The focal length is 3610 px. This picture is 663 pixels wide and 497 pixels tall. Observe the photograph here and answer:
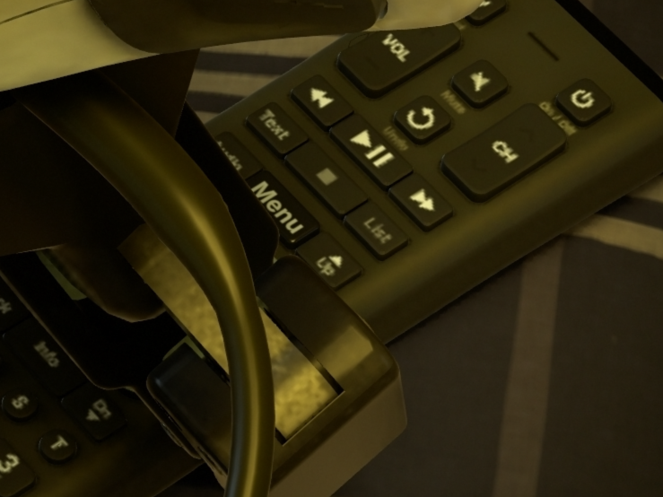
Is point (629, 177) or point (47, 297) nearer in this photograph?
point (47, 297)

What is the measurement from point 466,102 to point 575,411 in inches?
2.13

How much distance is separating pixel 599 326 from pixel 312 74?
2.50 inches

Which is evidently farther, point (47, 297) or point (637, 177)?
point (637, 177)

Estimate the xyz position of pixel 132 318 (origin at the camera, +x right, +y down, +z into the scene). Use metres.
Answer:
(-0.027, 0.009, 0.481)

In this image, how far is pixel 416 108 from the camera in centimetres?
59.3

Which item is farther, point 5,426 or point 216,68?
point 216,68

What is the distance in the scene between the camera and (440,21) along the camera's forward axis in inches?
15.52

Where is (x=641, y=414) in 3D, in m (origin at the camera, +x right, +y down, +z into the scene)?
(0.051, 0.027, 0.594)

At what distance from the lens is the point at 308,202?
0.583 m

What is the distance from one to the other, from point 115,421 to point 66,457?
0.010 m

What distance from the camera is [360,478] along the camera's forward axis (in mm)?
577

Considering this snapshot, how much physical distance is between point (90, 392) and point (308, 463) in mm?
86

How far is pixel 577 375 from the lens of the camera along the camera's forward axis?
0.594 metres

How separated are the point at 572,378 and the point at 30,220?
0.529 ft

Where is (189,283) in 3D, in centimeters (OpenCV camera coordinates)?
(-1.9, 0.5, 47.7)

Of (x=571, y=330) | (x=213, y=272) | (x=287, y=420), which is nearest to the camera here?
(x=213, y=272)

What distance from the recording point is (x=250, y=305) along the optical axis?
415 mm

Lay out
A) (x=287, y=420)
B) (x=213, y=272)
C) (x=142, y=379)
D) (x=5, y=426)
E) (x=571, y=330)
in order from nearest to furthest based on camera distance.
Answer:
(x=213, y=272), (x=287, y=420), (x=142, y=379), (x=5, y=426), (x=571, y=330)

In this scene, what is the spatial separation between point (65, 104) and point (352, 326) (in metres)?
0.067

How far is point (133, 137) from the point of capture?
42.0 cm

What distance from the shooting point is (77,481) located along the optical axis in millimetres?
551

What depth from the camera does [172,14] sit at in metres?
0.394
